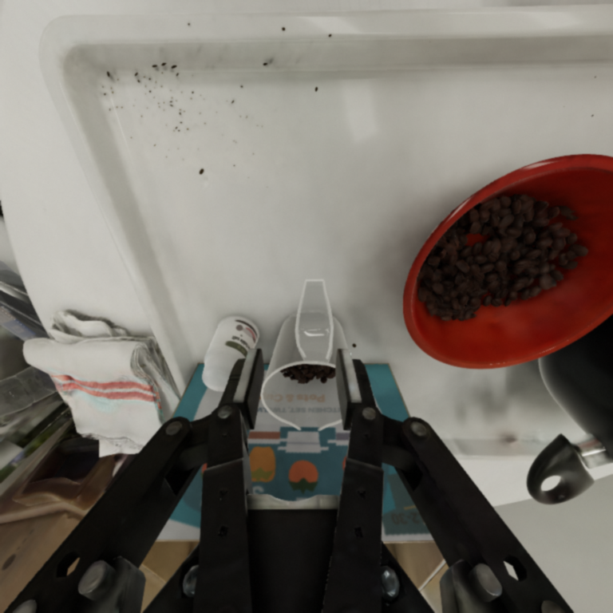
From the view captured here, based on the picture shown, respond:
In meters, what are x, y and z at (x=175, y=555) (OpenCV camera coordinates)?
(-0.128, 0.244, 0.242)

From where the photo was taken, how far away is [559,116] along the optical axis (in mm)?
170

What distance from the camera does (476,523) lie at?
7.1 cm

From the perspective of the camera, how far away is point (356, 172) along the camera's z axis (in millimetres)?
191

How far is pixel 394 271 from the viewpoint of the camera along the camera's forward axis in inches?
9.21

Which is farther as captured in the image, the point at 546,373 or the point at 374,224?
the point at 546,373

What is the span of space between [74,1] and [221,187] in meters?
0.125

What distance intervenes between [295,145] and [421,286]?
0.500ft

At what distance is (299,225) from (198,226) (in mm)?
89

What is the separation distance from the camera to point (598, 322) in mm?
190

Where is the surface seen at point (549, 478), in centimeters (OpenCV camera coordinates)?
(43.6, 30.8, 44.2)

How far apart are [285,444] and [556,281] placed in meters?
0.272

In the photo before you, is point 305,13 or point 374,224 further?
point 374,224

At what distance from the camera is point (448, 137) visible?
178 millimetres

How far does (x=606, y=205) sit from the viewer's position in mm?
163

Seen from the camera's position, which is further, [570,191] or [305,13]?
[570,191]

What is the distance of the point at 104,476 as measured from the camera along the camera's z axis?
465 mm
